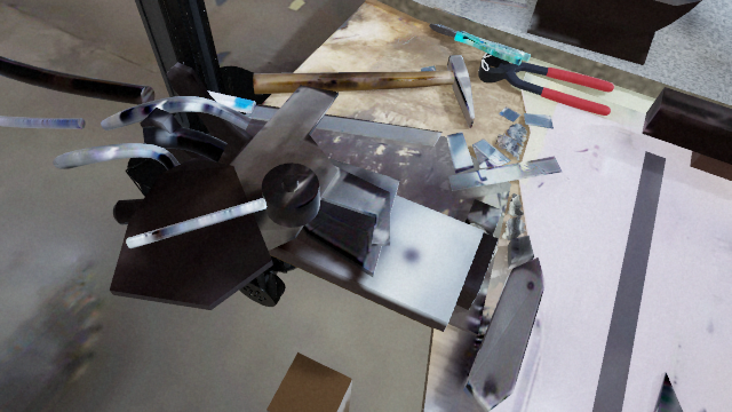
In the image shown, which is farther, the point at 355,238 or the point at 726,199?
the point at 726,199

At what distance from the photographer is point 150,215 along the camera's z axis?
19.69 inches

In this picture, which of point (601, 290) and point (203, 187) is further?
point (601, 290)

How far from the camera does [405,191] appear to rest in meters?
0.70

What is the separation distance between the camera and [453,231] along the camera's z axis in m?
0.57

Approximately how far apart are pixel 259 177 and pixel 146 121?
0.435 ft

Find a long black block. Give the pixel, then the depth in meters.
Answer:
(714, 147), 0.705 meters

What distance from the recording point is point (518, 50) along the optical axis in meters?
0.85

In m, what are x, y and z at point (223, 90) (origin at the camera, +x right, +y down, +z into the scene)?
(-0.433, -0.350, 1.595)

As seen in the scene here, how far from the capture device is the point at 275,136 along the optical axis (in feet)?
1.92

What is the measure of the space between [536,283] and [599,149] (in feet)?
0.88

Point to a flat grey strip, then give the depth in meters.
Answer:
(634, 284), 0.640 meters

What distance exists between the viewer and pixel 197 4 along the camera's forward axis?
1337 mm

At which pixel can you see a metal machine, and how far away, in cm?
[237, 182], 52.7 cm

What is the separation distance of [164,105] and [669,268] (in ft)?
2.07

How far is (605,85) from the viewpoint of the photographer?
813mm

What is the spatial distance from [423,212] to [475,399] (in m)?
0.20

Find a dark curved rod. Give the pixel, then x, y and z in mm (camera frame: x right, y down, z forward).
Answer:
(55, 77), at (-361, -150, 609)

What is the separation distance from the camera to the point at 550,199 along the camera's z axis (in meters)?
0.71

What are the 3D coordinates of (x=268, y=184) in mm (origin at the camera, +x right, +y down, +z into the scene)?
(-95, -21, 509)

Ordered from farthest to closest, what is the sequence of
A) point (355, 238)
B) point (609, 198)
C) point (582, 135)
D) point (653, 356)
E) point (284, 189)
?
point (582, 135) > point (609, 198) > point (653, 356) > point (355, 238) > point (284, 189)

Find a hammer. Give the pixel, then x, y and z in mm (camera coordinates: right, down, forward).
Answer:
(404, 80), at (58, -190, 796)

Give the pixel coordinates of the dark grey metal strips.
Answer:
[667,395]
